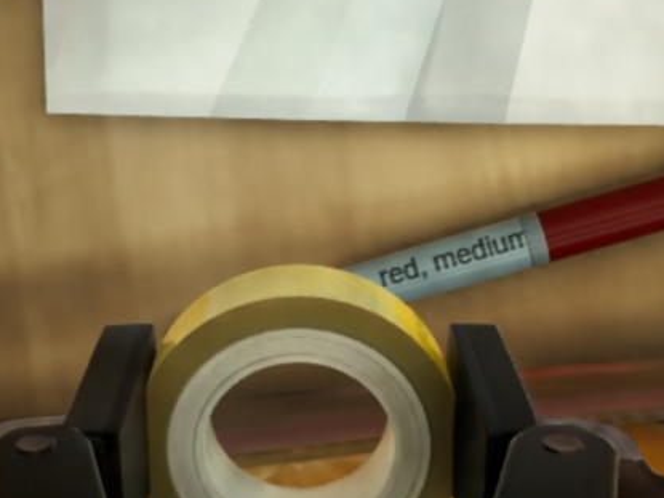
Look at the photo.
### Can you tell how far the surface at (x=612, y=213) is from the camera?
~10.4 inches.

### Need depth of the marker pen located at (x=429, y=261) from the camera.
~10.5 inches.

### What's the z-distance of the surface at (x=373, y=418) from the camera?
~10.0 inches.

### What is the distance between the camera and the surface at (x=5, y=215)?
~10.7 inches.

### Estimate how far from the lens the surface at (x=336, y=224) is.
~10.8 inches.

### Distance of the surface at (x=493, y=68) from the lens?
~10.2 inches.

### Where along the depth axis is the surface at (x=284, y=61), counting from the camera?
~10.1 inches.

